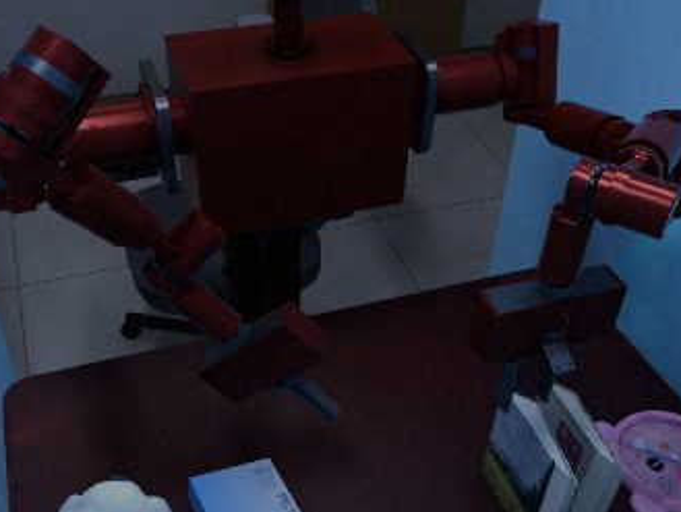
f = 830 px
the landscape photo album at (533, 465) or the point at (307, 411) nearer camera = landscape photo album at (533, 465)
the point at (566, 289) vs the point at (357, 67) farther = point at (357, 67)
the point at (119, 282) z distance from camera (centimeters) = 262
